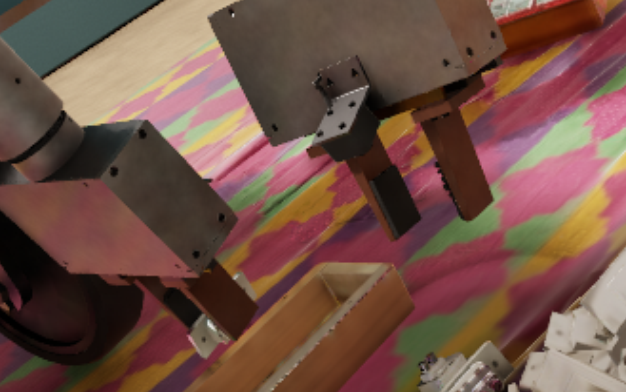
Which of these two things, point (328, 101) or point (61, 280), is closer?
point (328, 101)

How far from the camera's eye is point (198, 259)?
68.4cm

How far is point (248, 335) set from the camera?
847 millimetres

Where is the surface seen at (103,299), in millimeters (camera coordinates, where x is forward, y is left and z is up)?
(926, 155, -77)

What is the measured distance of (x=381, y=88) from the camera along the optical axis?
63.6cm

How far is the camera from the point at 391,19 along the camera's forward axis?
24.23 inches

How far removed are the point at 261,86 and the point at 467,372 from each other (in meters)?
0.194

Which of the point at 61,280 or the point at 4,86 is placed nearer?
the point at 4,86

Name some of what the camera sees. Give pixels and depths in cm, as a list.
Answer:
- empty wooden box [311, 368]: 78.5 cm
- red switchboard [548, 10]: 115.9 cm

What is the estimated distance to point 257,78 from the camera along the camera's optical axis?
26.86 inches

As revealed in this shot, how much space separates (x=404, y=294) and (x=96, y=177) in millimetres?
270

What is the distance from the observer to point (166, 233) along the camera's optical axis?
0.671 metres

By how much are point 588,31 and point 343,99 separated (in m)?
0.580

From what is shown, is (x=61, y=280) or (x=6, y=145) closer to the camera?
(x=6, y=145)

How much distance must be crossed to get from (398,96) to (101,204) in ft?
0.566

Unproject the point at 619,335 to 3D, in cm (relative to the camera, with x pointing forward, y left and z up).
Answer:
(60.5, -15.2, -7.0)

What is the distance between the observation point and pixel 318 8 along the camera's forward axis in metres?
0.638

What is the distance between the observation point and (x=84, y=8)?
2.364 m
